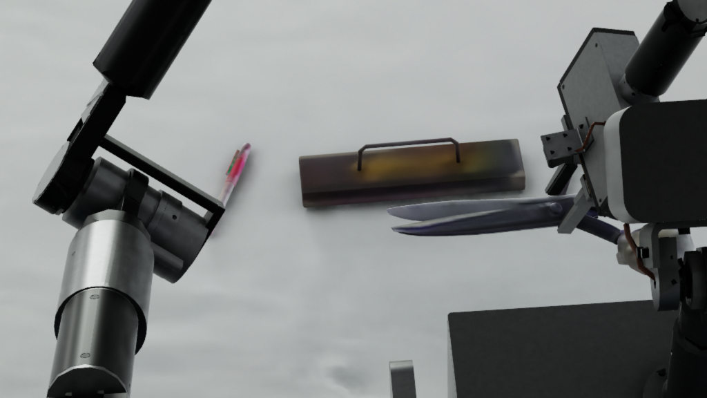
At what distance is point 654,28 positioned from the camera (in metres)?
1.849

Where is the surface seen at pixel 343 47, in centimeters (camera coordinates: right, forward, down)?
(-1.1, 238.2, -16.7)

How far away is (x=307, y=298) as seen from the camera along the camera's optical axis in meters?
2.117

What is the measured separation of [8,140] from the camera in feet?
7.515

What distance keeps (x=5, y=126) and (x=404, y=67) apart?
0.435 meters

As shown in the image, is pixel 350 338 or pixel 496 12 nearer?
pixel 350 338

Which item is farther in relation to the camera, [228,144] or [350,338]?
[228,144]

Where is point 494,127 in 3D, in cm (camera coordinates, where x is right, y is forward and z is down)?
(14.9, 228.0, -7.6)

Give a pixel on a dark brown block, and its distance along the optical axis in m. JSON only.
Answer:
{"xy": [437, 169], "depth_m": 2.207}

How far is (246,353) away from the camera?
2068mm

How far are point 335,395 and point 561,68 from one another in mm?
518

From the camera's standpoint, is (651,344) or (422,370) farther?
(422,370)

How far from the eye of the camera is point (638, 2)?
7.930 feet

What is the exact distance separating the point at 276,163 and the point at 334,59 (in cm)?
17.2

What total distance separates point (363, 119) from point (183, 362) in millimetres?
376

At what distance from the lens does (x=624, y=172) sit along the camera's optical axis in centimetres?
122.8

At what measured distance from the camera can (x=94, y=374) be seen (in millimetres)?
1428

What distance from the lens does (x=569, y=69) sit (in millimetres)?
1986
